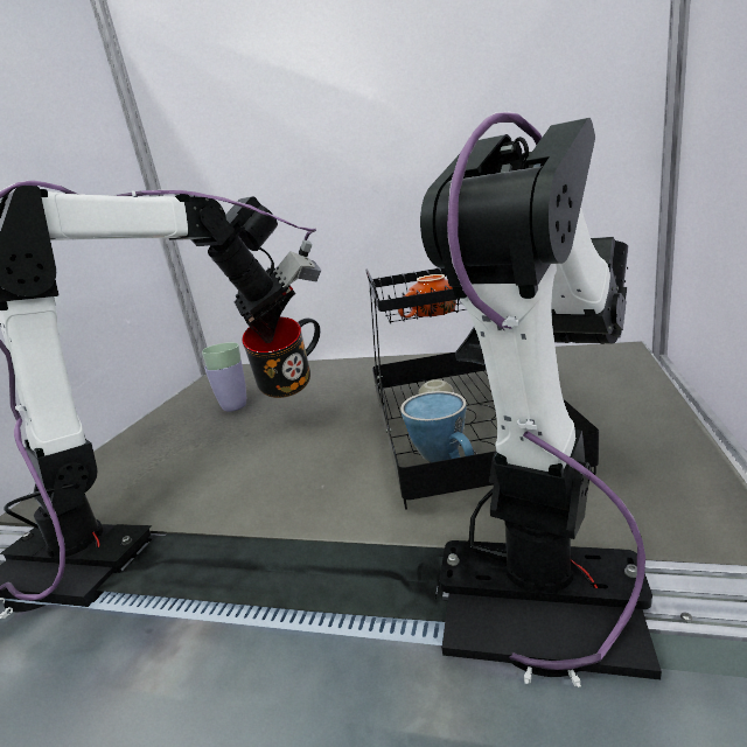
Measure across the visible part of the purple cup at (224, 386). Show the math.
True size ≈ 6.9 cm
Endpoints: (212, 389), (244, 383)
Size in pixels = √((244 − 212)² + (389 − 383)²) = 33 px
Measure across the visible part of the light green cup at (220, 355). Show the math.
True size ≈ 7.6 cm
Endpoints: (204, 360), (240, 351)
Size in pixels = √((240 − 204)² + (360 − 351)²) = 37 px
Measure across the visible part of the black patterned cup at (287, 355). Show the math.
True size ≈ 13.2 cm
Endpoints: (277, 324), (299, 390)
Size in pixels = √((299 − 277)² + (390 − 324)²) = 70 px
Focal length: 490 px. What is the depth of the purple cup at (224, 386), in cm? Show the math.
Distance = focal length × true size / size in pixels = 490 × 6.9 / 33 = 102.5 cm
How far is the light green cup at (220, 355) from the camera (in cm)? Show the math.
Distance = focal length × true size / size in pixels = 490 × 7.6 / 37 = 100.6 cm
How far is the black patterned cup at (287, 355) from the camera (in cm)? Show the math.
Distance = focal length × true size / size in pixels = 490 × 13.2 / 70 = 92.4 cm
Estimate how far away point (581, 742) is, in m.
0.369
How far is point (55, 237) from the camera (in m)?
0.596
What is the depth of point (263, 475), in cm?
81.6
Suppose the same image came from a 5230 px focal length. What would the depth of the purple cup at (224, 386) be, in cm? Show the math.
Distance = focal length × true size / size in pixels = 5230 × 6.9 / 33 = 1093.5 cm
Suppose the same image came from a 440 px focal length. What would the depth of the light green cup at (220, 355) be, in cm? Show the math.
Distance = focal length × true size / size in pixels = 440 × 7.6 / 37 = 90.4 cm
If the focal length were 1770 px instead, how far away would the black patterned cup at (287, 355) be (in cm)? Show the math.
Distance = focal length × true size / size in pixels = 1770 × 13.2 / 70 = 333.8 cm
